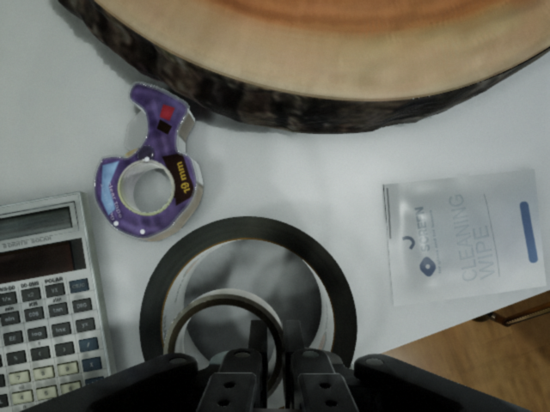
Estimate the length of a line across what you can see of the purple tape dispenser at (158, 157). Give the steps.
Physical size ≈ 7.5 cm
Edges: (126, 235), (183, 99)
Size in pixels = √((183 - 126)² + (235 - 99)²) = 147 px
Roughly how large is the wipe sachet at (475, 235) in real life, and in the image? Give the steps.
Physical size ≈ 8.5 cm
Edges: (388, 245), (540, 229)
Size in pixels = √((540 - 388)² + (245 - 229)²) = 153 px
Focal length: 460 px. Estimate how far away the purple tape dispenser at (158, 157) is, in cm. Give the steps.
Depth = focal length · physical size / size in pixels = 460 · 7.5 / 147 = 23.5 cm
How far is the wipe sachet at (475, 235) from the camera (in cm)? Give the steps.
Depth = focal length · physical size / size in pixels = 460 · 8.5 / 153 = 25.6 cm
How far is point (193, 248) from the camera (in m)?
0.21
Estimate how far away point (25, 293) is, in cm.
24.2
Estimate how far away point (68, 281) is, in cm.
24.3
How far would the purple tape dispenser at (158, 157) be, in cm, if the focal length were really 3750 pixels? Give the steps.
Depth = focal length · physical size / size in pixels = 3750 · 7.5 / 147 = 191.3 cm
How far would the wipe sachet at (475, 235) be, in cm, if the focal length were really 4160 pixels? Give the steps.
Depth = focal length · physical size / size in pixels = 4160 · 8.5 / 153 = 231.1 cm
